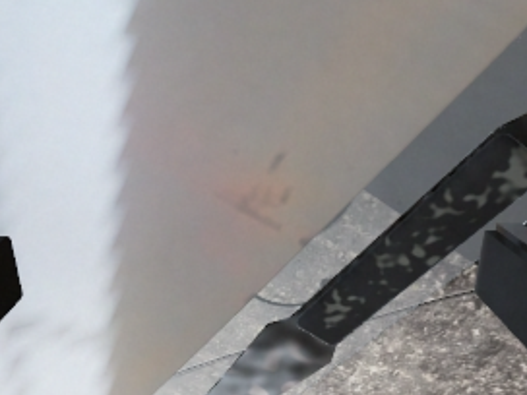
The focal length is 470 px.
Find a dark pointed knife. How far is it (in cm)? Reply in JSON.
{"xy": [506, 173], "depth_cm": 11.5}
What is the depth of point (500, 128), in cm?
11.2
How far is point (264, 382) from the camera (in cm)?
18.2
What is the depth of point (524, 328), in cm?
7.0
